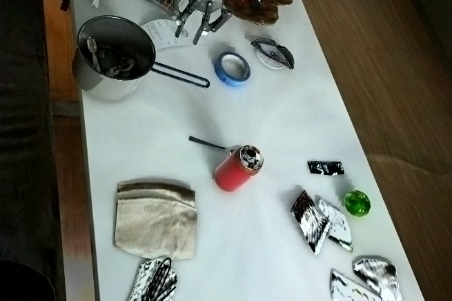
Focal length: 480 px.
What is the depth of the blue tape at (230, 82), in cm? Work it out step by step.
Physical size ~ 9.4 cm
Opposite edges: (219, 56), (244, 81)
Size in the image = sqrt((244 - 219)**2 + (81 - 56)**2) = 35 px
Depth = focal length * physical size / size in the image = 480 * 9.4 / 35 = 128.9 cm
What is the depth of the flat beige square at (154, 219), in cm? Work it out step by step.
Physical size ~ 16.8 cm
Opposite edges: (115, 217), (196, 222)
Size in the image = sqrt((196 - 115)**2 + (222 - 217)**2) = 81 px
Depth = focal length * physical size / size in the image = 480 * 16.8 / 81 = 99.6 cm
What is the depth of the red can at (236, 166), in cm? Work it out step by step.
Physical size ~ 6.4 cm
Opposite edges: (228, 157), (249, 179)
Size in the image = sqrt((249 - 228)**2 + (179 - 157)**2) = 30 px
Depth = focal length * physical size / size in the image = 480 * 6.4 / 30 = 102.4 cm
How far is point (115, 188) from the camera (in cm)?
96.8
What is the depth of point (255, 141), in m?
1.18
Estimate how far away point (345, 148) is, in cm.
129.8
